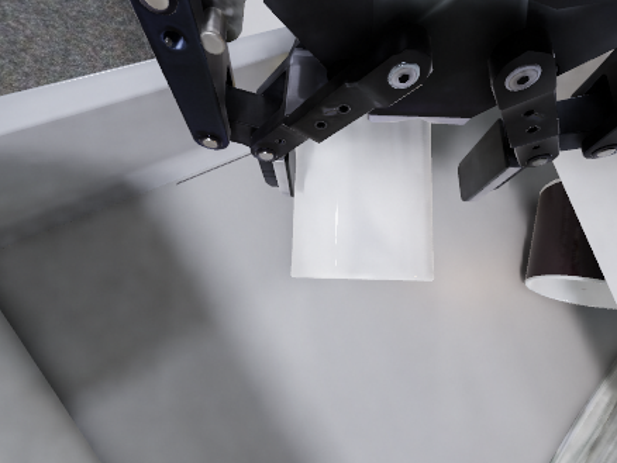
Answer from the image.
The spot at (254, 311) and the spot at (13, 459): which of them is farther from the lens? spot at (254, 311)
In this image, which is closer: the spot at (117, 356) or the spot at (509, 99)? spot at (509, 99)
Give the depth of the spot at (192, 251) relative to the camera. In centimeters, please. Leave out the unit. 18.5
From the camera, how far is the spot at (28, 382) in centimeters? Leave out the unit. 14.2
